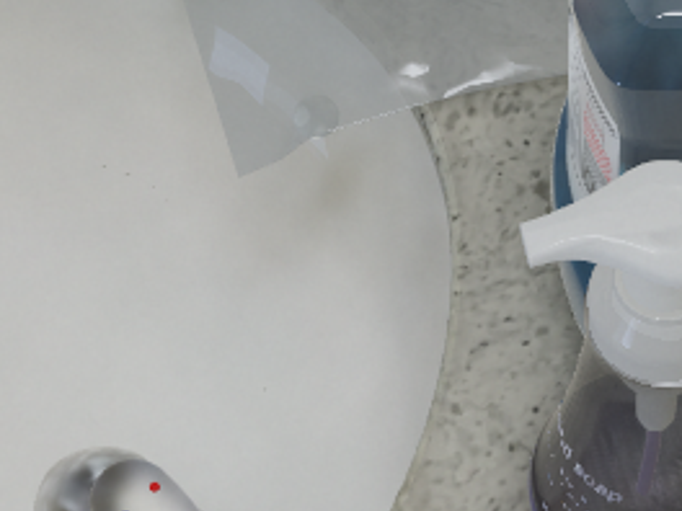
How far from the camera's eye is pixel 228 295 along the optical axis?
1.016 meters

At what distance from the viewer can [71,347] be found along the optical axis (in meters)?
1.018

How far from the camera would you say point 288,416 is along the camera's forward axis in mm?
998

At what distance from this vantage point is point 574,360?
855 millimetres

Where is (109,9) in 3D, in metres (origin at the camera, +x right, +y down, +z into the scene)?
(-0.091, -0.097, 1.008)

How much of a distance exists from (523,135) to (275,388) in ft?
0.551

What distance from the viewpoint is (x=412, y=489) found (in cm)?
83.7

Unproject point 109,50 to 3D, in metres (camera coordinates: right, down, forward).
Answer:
(-0.092, -0.082, 1.017)

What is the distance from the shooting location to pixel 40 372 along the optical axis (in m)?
1.014

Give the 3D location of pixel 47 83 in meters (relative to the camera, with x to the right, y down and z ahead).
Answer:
(-0.117, -0.069, 1.026)

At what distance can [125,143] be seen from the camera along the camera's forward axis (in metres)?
1.027

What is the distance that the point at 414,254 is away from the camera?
3.201ft

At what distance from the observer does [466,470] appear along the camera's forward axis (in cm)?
83.9
